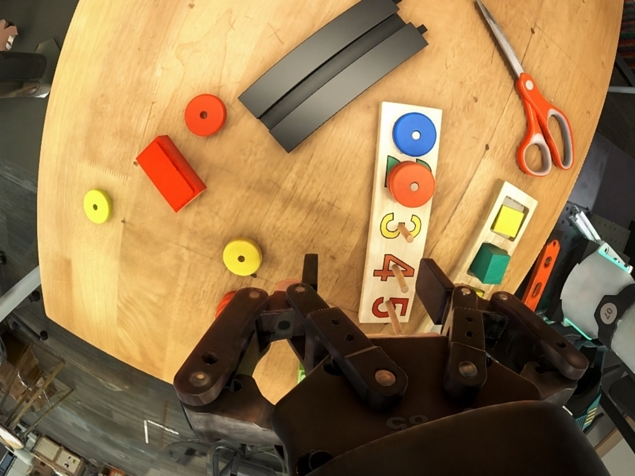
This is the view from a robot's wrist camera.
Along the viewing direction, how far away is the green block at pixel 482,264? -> 26.4 centimeters
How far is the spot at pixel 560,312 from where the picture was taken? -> 42.8 centimeters
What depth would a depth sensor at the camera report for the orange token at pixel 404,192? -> 22.8 centimeters
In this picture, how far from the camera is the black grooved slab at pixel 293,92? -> 22.4 centimeters
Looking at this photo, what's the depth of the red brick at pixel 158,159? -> 22.3 centimeters
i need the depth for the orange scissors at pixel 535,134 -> 22.8 centimeters
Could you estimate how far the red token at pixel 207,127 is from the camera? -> 22.8 centimeters
